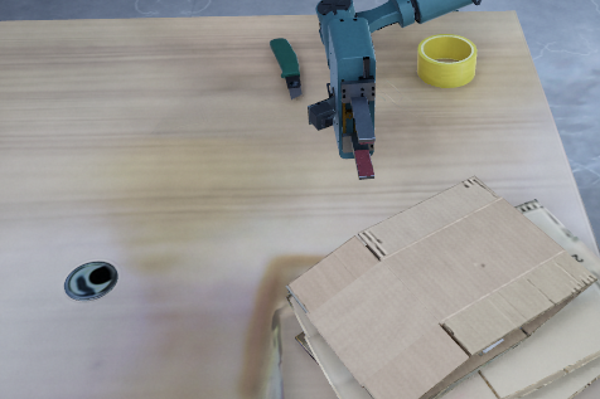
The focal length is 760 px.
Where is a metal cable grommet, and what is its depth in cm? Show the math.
Location: (82, 285)
Edge pixels: (65, 281), (117, 281)
Apparent size = 117 - 65 = 52 px
Real size: about 5.9 cm
Depth = focal length * real size / apparent size = 760 * 5.9 / 52 = 86.2 cm
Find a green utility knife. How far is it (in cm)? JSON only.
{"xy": [285, 58], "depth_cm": 118.8}
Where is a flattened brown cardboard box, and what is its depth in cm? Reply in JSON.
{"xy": [402, 336], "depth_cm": 71.5}
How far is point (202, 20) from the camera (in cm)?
130.1
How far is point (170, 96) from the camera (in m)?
1.142
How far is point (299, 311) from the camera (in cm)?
78.6
